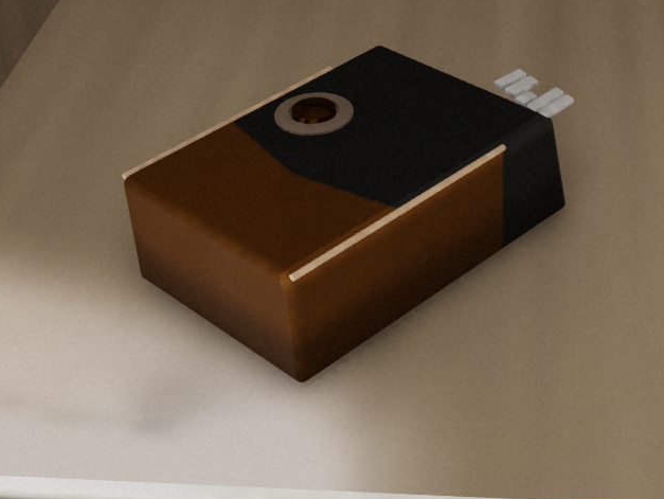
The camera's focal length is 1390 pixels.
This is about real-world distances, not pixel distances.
A straight line from point [299, 326] to point [460, 265] would be 0.050m long.
Looking through the camera, point [181, 190] is about 0.305m away.
From where the picture was taken, point [169, 196] is about 0.303m away.
The camera sees point [299, 326] at a depth of 0.284m.
From where the picture was taken, point [323, 282] is about 0.284m away.
In this image, the depth of point [259, 356] is roughly 0.300m.
Along the camera's viewing axis, point [499, 182] is 0.314m out.
The real-world distance between point [169, 196] and point [181, 190] is approximately 0.003m.
